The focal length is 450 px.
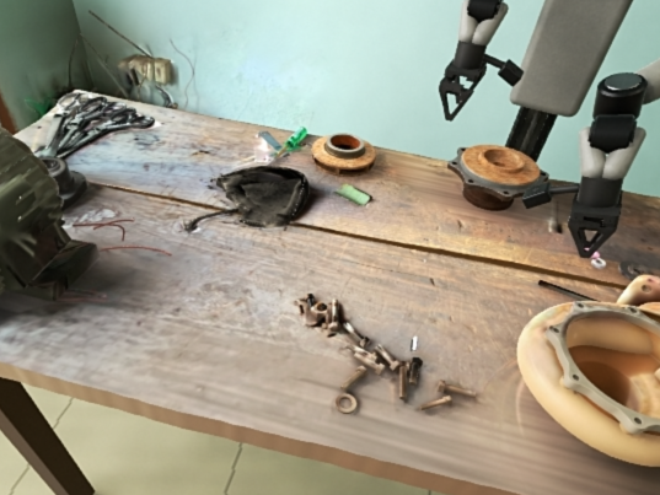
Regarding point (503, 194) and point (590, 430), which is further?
point (503, 194)

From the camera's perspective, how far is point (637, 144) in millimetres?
708

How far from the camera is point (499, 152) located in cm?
95.2

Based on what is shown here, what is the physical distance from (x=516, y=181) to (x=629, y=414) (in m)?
0.499

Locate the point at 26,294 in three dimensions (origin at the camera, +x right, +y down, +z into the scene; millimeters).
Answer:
(-458, 71, 650)

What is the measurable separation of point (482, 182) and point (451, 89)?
0.203 metres

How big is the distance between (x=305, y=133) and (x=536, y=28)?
591 millimetres

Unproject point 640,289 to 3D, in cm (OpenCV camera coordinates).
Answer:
(42.7, 6.0, 64.1)

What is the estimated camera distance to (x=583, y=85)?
1132 millimetres

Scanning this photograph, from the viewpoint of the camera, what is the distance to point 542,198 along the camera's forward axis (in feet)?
2.560

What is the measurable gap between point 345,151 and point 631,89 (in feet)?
1.610

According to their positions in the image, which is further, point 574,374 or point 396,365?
point 396,365

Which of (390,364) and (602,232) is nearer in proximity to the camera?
(390,364)

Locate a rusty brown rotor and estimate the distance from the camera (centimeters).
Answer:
(336, 152), 98.0 centimeters

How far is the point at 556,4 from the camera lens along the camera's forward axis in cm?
107.0

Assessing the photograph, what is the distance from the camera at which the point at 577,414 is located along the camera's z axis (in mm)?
501

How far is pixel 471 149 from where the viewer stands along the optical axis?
95.9 cm

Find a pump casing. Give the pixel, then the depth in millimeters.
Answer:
(654, 361), 597 millimeters

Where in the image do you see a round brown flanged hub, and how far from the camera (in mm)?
[477,170], 895 mm

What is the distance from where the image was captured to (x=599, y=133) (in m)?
0.717
